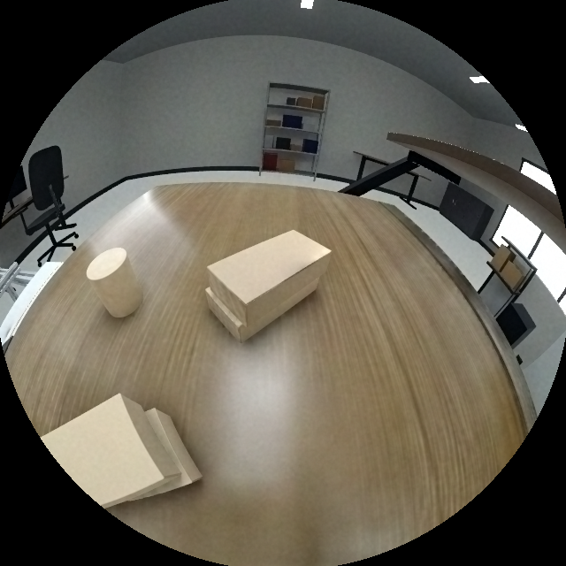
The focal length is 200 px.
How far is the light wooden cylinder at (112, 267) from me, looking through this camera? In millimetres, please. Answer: Around 76 millimetres
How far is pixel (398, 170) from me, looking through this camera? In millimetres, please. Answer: Around 278 millimetres
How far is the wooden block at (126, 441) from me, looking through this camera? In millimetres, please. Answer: Around 29 millimetres
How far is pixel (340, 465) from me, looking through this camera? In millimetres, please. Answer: Around 53 millimetres
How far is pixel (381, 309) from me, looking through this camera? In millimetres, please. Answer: Around 119 millimetres
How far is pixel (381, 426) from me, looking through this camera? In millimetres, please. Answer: Around 65 millimetres
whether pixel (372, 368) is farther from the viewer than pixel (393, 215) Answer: No
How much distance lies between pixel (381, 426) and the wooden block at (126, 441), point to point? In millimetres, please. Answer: Around 97 millimetres
